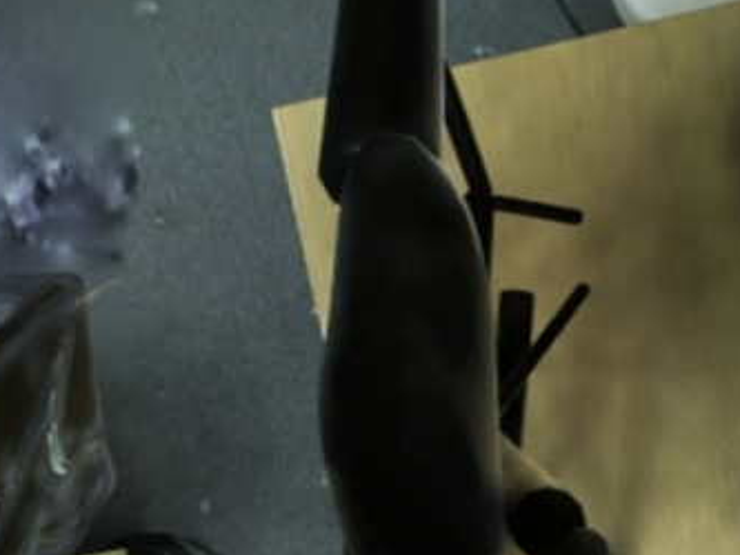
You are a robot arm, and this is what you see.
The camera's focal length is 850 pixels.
Operator: Estimate, in the real 3D scene, the distance from the spot at (725,356) to the small black tripod at pixel (390,473). (in centimeters) Format: JSON
Robot: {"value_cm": 26.5}
Operator: Where along the depth axis is the small black tripod at pixel (390,473), counting from the camera, in centimeters? Format: JSON
Robot: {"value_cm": 6.8}
Operator: What is the true 3D distance from the spot at (321,167) to the spot at (738,3), in centimeters? Format: JSON
Robot: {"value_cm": 26.8}
Operator: Looking at this photo, what's the depth of the spot at (321,167), in centimeters? Format: JSON
Robot: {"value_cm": 9.8}
Operator: Give me the depth of the spot at (738,3). (in centimeters) Format: JSON
Robot: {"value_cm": 30.7}
Operator: Can you measure the spot at (345,453) to the spot at (592,542), in centimeters? Format: JSON
Robot: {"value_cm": 2.6}
Operator: Find the distance between the spot at (592,542) and the camera. (in centimeters) Format: JSON
Robot: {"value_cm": 7.8}
